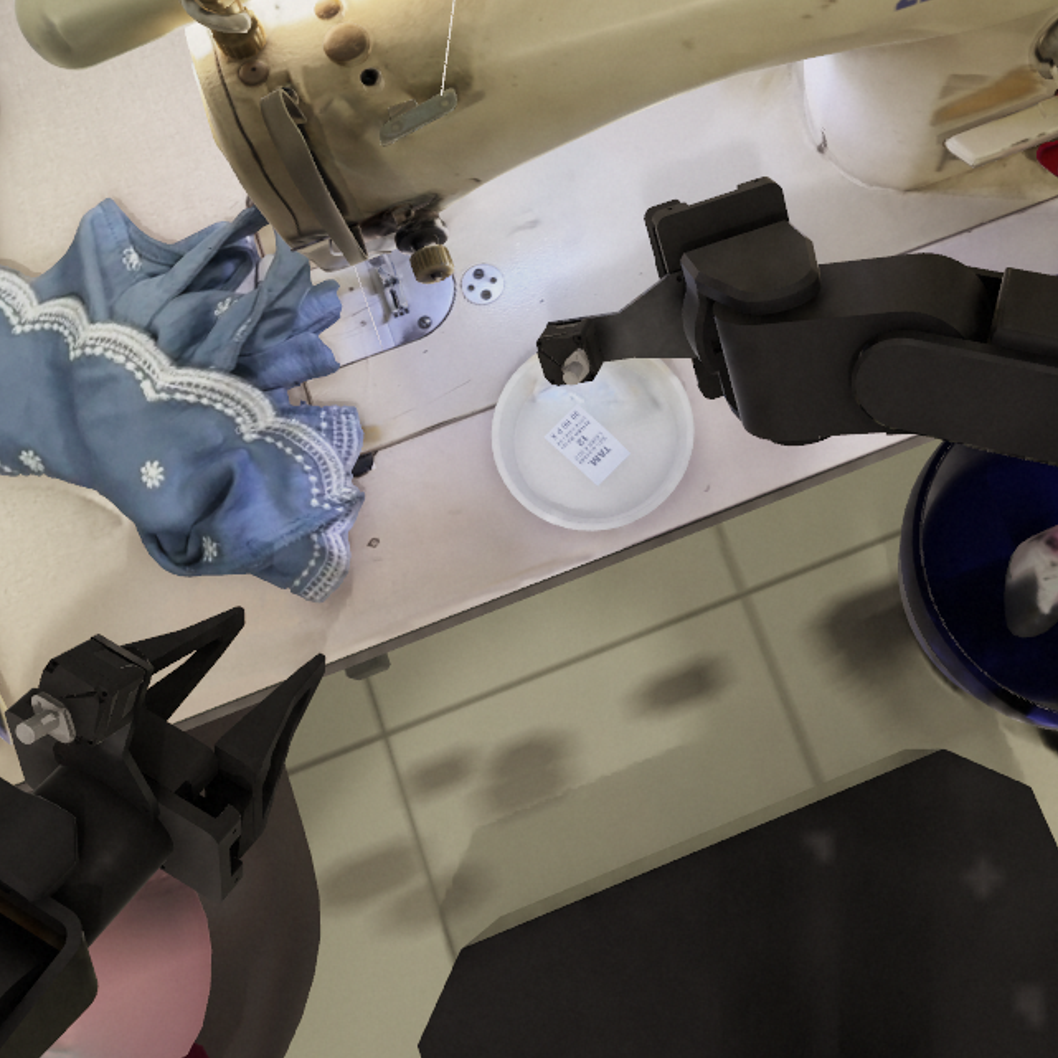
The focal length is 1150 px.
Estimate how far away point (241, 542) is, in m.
0.608
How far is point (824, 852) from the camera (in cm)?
106.4
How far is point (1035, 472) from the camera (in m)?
1.337
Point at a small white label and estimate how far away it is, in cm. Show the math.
Location: (583, 434)
Opposite edges: (561, 421), (613, 468)
Size in the image = √((613 − 561)² + (468 − 421)²) = 70 px
Physical size ≈ 4.0 cm
Distance from the camera = focal length × physical size / size in the image = 1150 × 4.0 / 70 = 65.7 cm
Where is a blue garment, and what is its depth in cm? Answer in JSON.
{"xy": [197, 372], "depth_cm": 60.2}
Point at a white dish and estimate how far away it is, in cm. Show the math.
Location: (628, 408)
Opposite edges: (491, 439), (693, 447)
Size in the image = √((693 − 491)² + (447 − 439)²) = 202 px
Physical size ≈ 10.9 cm
Distance from the camera = focal length × physical size / size in the image = 1150 × 10.9 / 202 = 62.1 cm
